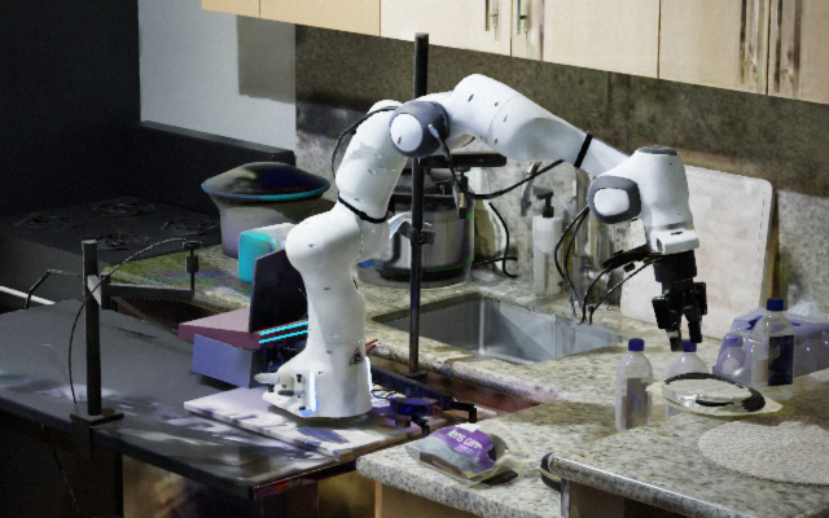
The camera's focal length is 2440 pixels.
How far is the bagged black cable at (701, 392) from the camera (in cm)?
442.6
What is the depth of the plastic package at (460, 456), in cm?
437.4
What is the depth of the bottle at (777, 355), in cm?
434.4
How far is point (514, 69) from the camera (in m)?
5.613
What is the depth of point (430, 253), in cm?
560.5
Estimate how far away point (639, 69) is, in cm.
494.1
